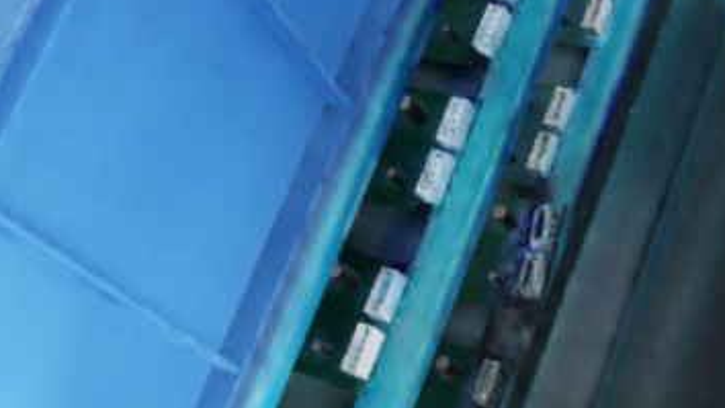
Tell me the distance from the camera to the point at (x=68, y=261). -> 37.9 cm
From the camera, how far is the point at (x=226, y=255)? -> 48.1 cm
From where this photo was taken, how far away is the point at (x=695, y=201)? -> 107.3 cm
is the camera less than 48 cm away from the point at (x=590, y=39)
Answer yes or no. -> no
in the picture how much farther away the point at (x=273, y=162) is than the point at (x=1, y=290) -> 11.8 cm
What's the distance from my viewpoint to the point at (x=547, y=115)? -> 73.3 cm
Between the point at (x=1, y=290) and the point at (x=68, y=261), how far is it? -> 2.0 cm
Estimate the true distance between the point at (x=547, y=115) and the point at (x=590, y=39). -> 5.6 cm
